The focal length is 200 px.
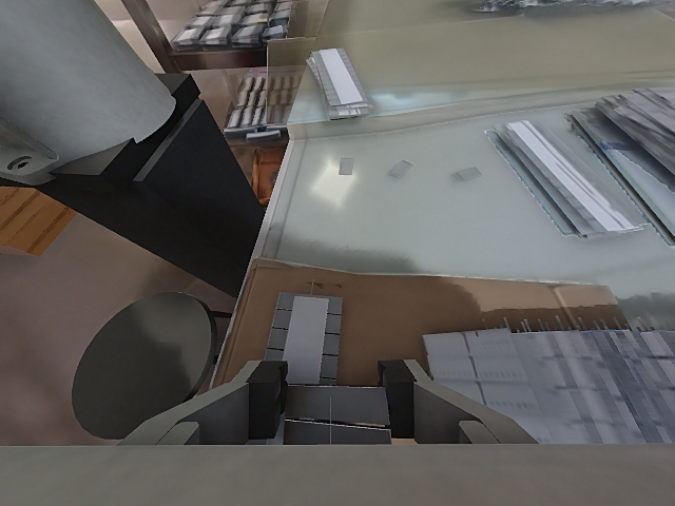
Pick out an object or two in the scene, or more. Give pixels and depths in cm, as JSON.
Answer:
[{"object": "stool", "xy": [173, 335], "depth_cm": 44.5}]

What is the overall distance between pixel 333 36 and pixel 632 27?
1.316 feet

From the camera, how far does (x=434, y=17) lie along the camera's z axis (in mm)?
313

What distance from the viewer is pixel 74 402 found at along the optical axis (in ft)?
1.299

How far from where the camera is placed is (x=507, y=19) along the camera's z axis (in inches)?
11.77

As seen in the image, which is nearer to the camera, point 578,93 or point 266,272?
point 266,272

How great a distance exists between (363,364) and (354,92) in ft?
0.784

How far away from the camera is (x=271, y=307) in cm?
12.4

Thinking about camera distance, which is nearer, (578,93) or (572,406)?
(572,406)

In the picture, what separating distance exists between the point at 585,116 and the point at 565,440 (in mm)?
288

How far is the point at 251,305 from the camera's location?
0.125m

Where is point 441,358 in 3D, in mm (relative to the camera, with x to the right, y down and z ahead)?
(53, 54, 104)

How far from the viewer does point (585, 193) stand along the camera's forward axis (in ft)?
0.497

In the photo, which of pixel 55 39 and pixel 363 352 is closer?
pixel 363 352

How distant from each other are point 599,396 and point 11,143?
411 millimetres

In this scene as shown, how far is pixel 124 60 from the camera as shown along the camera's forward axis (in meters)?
0.174

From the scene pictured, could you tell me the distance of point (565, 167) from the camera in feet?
0.540

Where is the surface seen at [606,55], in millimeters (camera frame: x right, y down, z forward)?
(317, -233, 238)
